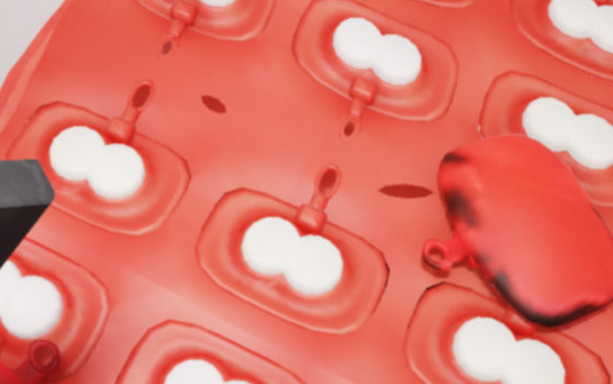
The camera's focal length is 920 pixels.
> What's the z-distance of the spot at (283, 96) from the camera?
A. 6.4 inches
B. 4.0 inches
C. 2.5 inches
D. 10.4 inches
D.
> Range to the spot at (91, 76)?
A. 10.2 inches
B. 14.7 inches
A.
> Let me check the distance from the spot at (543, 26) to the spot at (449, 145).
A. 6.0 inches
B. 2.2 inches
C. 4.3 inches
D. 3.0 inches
B.
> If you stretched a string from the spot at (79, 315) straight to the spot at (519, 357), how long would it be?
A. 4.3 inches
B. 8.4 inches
A.
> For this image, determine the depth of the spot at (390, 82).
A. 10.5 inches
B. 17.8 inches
A.
